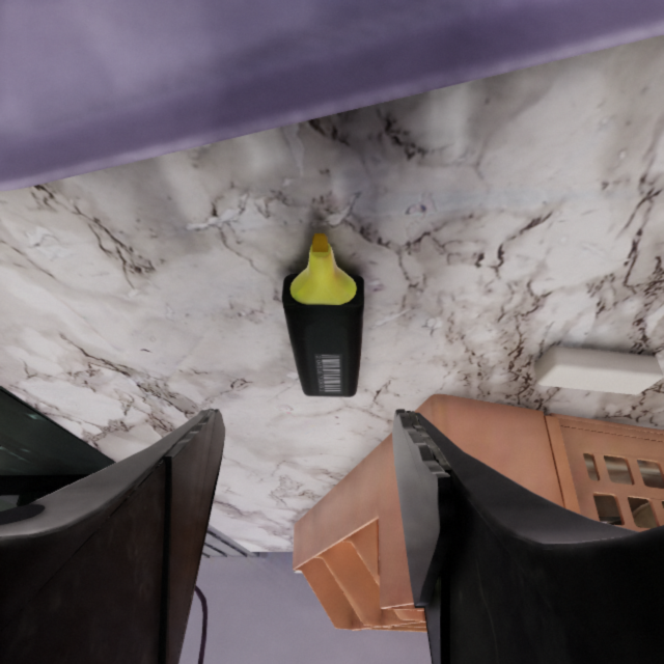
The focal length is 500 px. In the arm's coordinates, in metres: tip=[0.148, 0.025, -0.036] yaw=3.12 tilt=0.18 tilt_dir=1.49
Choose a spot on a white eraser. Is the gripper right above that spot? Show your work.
White eraser: at (628, 367)
Going straight down, the gripper lands at: (320, 292)
Error right in the picture ≈ 0.124 m
Error up in the picture ≈ -0.055 m
Picture right, in the arm's axes = (cos(yaw), sin(yaw)) = (cos(3.12), sin(3.12)) = (-1.000, 0.022)
Picture up, in the arm's axes = (-sin(yaw), cos(yaw)) = (-0.022, -1.000)
Move = error right × picture right + error up × picture up = 0.124 × (-1.000, 0.022) + (-0.055) × (-0.022, -1.000) = (-0.123, 0.058) m
Goal = tip + move = (0.148, 0.025) + (-0.123, 0.058) = (0.025, 0.083) m
Distance to move = √((-0.123)² + 0.058²) = 0.136 m
Lined up (within 0.02 m)? 0.136 ≥ 0.02, so no
